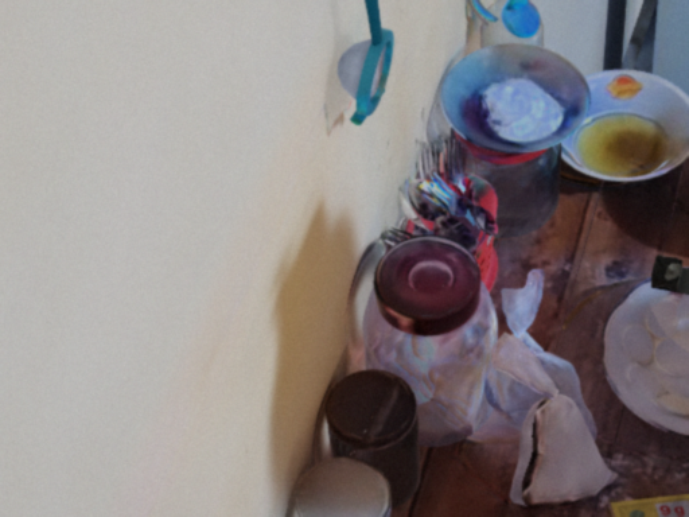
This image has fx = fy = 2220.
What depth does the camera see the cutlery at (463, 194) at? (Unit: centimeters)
230 cm
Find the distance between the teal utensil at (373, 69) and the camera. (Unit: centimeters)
187 cm
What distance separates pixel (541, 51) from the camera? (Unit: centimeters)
235 cm
